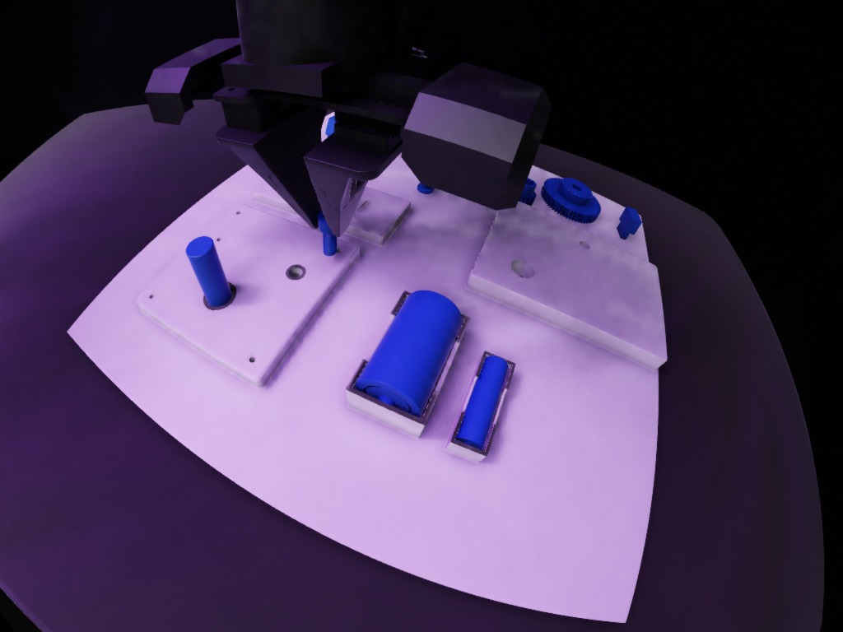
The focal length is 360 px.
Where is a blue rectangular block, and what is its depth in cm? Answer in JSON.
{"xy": [631, 216], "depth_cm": 28.0}
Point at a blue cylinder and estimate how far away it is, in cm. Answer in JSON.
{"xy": [213, 271], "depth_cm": 16.4}
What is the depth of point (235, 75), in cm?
9.7
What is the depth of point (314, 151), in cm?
12.1
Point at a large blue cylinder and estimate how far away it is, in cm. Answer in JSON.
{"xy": [421, 330], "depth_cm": 16.4}
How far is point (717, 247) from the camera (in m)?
0.360
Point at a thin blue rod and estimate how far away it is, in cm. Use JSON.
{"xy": [478, 402], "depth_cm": 16.6}
